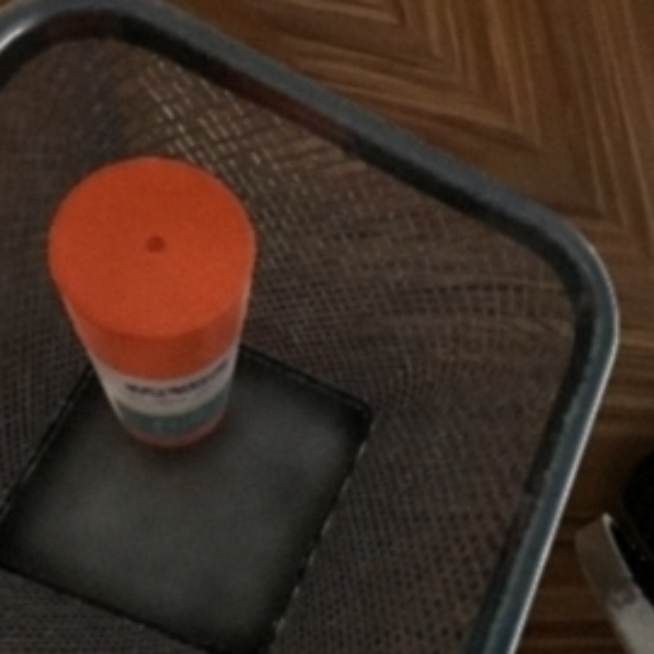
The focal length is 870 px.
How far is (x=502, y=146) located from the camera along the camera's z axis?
257 millimetres

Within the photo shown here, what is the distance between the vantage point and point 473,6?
269mm

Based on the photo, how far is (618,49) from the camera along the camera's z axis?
273mm

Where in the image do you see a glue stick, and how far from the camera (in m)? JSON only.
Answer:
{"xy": [148, 403], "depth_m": 0.165}

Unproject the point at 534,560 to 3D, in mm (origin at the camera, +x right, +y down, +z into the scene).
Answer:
(28, 32, 115)

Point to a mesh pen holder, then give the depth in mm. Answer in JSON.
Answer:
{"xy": [253, 546], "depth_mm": 216}

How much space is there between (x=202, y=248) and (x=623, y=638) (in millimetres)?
108

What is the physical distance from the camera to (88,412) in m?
0.220

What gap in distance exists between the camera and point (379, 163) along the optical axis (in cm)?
13.3

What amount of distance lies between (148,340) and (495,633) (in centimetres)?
6.0

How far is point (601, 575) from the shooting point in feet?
0.550

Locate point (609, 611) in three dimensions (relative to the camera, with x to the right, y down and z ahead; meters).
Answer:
(0.054, 0.055, 0.162)

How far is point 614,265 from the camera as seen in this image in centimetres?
25.2

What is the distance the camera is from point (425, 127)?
0.838 ft
